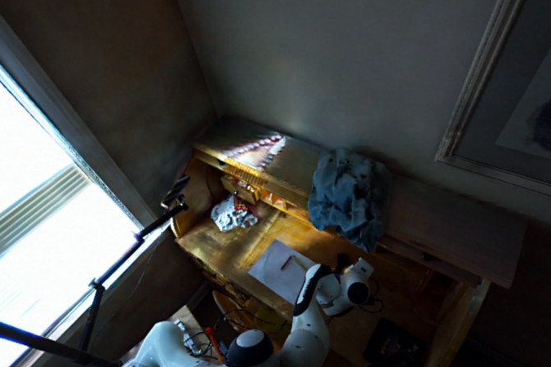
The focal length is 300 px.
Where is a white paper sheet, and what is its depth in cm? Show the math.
Position in the image: (291, 278)
Opposite edges: (270, 288), (295, 251)
Apparent span = √((295 - 270)² + (288 - 251)²) = 45 px
True span ≈ 21.1 cm
Distance = focal length × true span / apparent span = 300 × 21.1 / 45 = 140.7 cm
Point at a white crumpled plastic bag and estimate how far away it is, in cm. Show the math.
Position in the image: (240, 215)
Opposite edges: (217, 225), (246, 205)
Apparent span = √((246 - 217)² + (225 - 205)²) = 35 px
True span ≈ 17.9 cm
Distance = focal length × true span / apparent span = 300 × 17.9 / 35 = 153.4 cm
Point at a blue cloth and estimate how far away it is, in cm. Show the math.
Position in the image: (362, 216)
Opposite edges: (312, 181), (387, 213)
Apparent span = √((387 - 312)² + (213 - 181)²) = 82 px
True span ≈ 27.5 cm
Distance = focal length × true span / apparent span = 300 × 27.5 / 82 = 100.6 cm
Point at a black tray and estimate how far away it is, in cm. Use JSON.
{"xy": [382, 329], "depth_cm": 117.5}
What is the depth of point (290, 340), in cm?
78.6
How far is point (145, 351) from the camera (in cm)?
83.6
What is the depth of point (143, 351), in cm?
84.0
